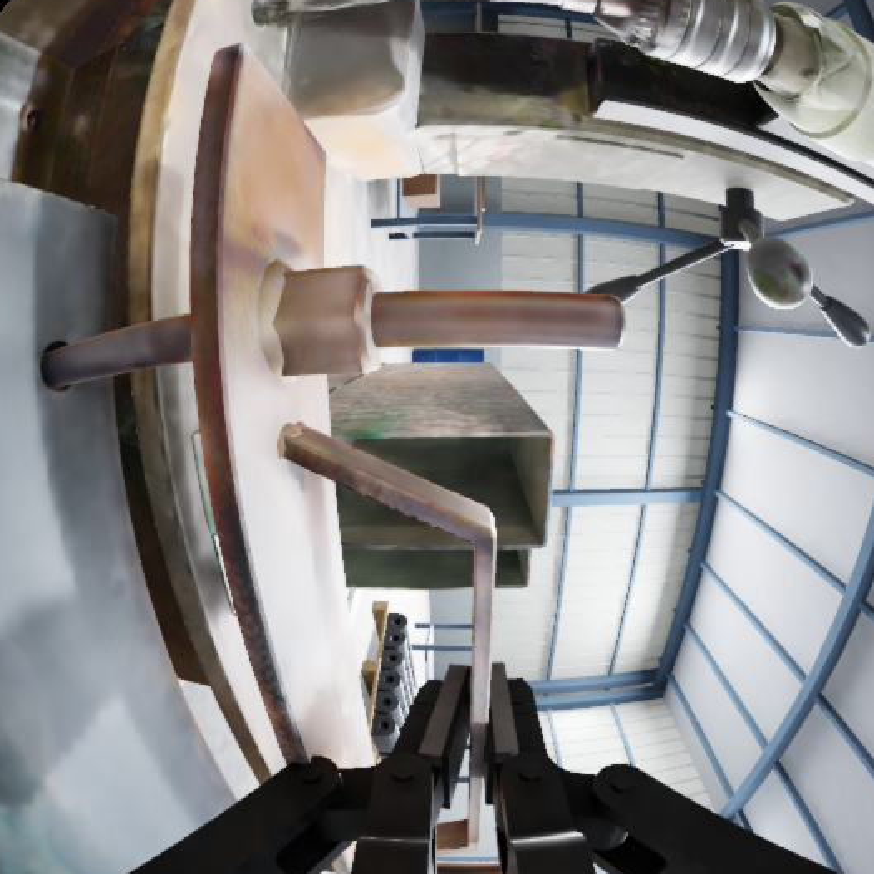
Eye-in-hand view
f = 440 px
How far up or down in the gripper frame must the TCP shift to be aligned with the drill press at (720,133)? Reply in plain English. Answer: The gripper's vertical error to the drill press at (720,133), expressed in its own frame, is 0.244m up.
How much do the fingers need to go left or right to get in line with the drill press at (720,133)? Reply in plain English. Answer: The lateral move that lines the hand up with the drill press at (720,133) is 0.153m right.
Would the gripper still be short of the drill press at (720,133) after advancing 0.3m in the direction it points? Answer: No
